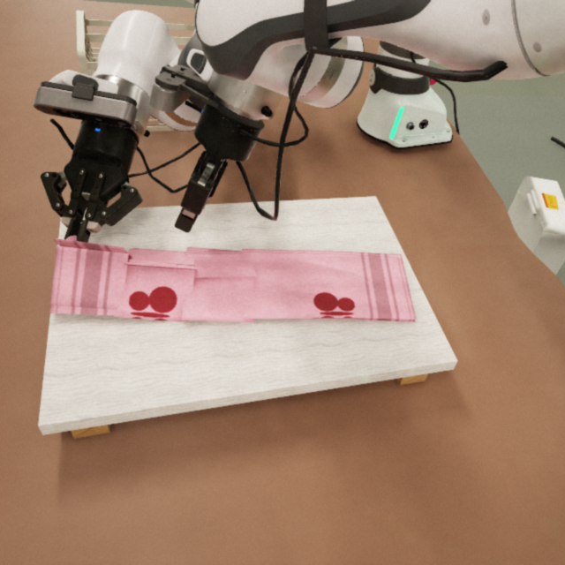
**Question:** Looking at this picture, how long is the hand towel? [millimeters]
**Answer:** 470 mm

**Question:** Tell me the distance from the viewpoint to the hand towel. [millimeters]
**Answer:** 747 mm

